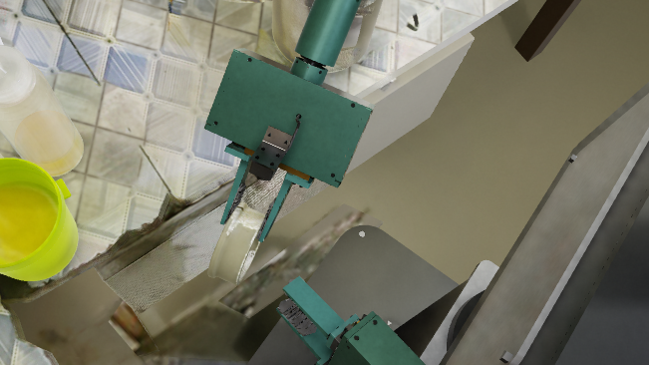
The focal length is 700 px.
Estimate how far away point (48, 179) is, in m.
0.79
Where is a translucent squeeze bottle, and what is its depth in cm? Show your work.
Location: (43, 117)
Endpoints: (9, 142), (63, 108)
Apparent size = sqrt((63 - 9)**2 + (142 - 108)**2) = 64 px
Physical size ~ 7.1 cm
Distance from the camera = focal length * physical size / apparent size = 700 * 7.1 / 64 = 77.7 cm
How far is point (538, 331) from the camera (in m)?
0.38
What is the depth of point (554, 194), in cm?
58.4
